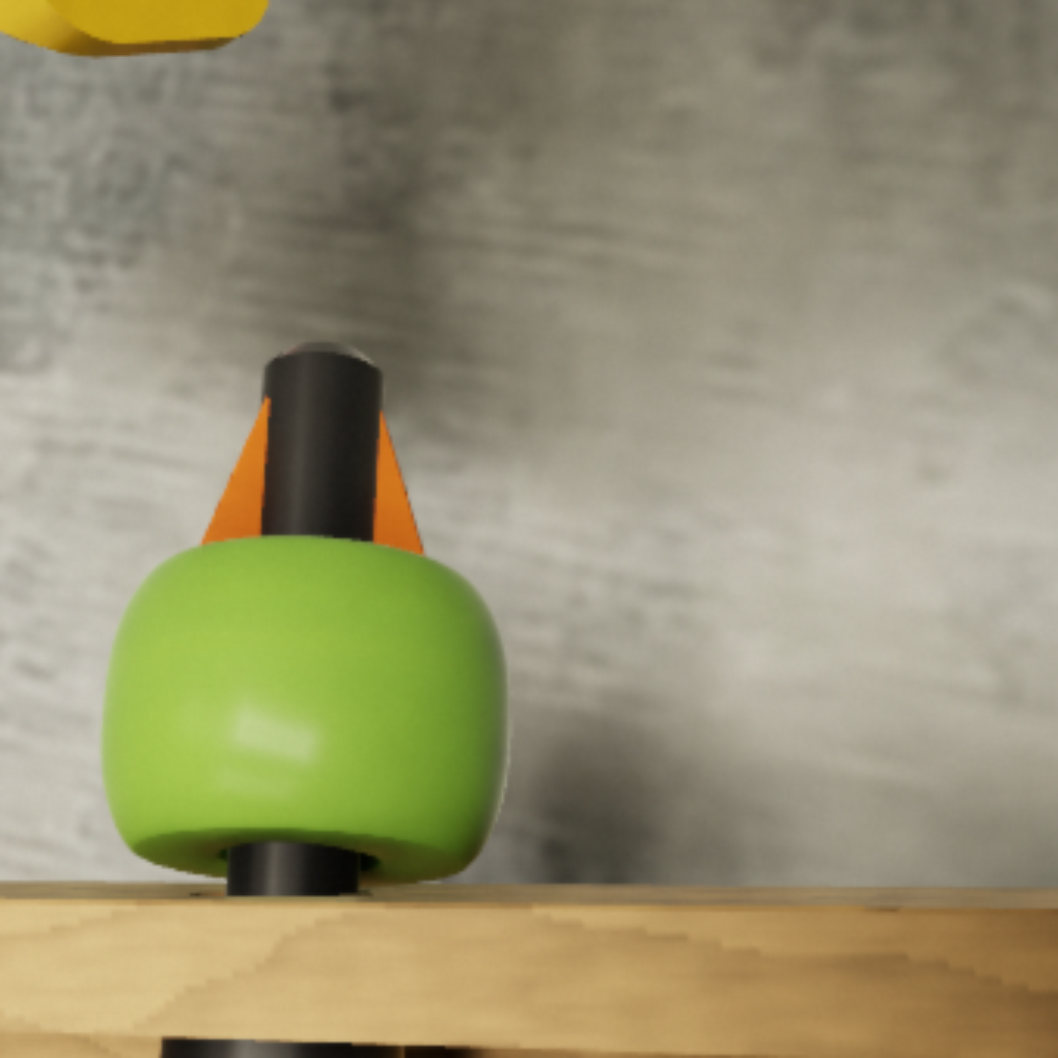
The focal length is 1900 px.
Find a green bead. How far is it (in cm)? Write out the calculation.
Location: (390, 754)
Opposite edges: (103, 700), (510, 718)
Apparent size = √((510 - 103)² + (718 - 700)²) = 407 px
True size ≈ 2.7 cm
Depth = focal length · true size / apparent size = 1900 · 2.7 / 407 = 12.6 cm
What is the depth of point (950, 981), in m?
0.100
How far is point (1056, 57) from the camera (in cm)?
19.5
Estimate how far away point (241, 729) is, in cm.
12.0
